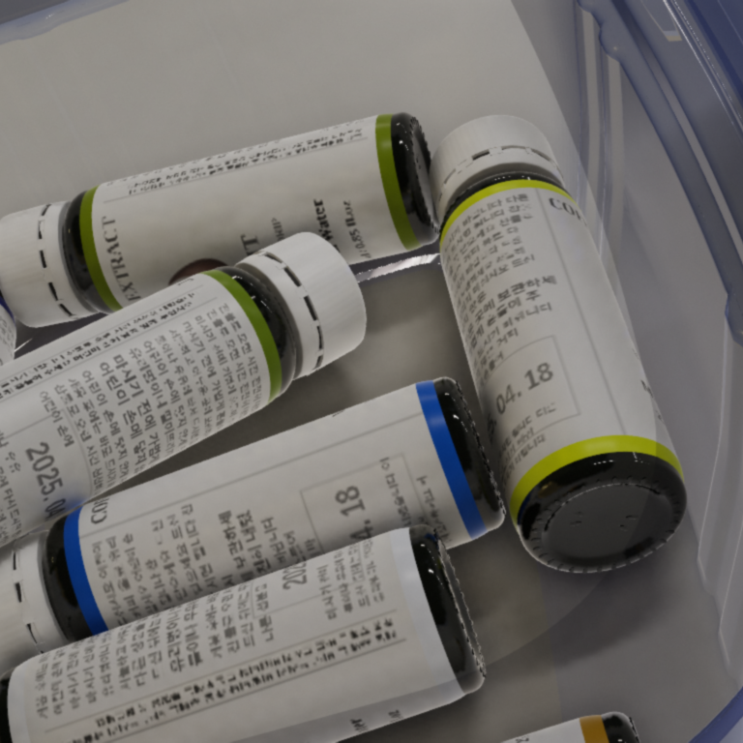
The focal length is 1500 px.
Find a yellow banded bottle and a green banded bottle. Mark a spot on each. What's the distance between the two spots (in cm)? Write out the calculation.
Yellow banded bottle: pixel (575, 342), depth ≈ 20.6 cm
Green banded bottle: pixel (181, 362), depth ≈ 22.1 cm
Difference in the image plane ≈ 5.6 cm
Depth difference = 22.1 - 20.6 = 1.5 cm
Total distance = √(difference in the image plane² + depth difference²) = √(5.6² + 1.5²) = 5.8 cm
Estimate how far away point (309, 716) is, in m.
0.190
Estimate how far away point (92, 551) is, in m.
0.208
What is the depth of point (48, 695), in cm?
19.4
